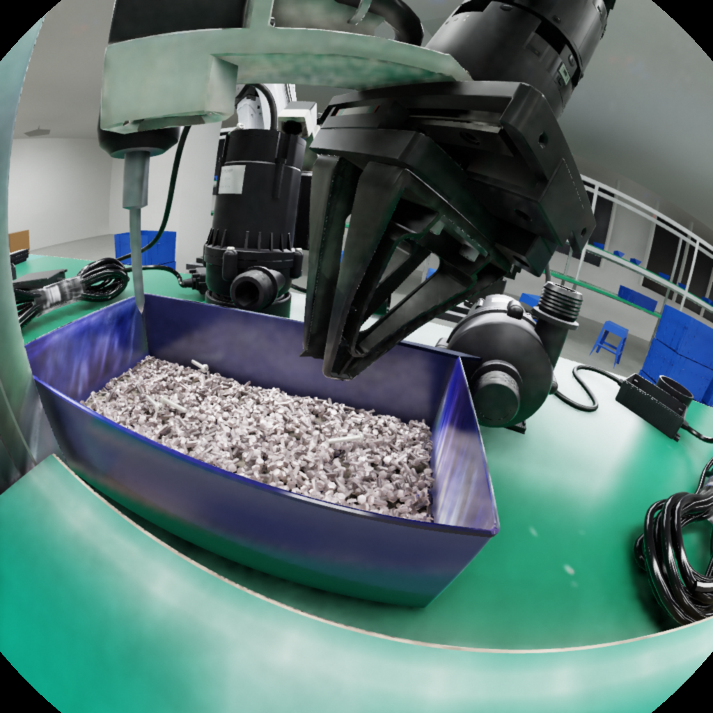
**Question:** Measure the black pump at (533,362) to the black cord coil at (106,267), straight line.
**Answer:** 46.9 cm

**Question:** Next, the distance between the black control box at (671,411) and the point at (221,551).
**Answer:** 41.7 cm

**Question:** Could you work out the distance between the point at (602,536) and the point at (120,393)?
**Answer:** 30.7 cm

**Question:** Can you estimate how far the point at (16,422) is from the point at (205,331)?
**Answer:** 13.9 cm

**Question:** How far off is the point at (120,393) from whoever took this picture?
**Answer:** 16.4 cm

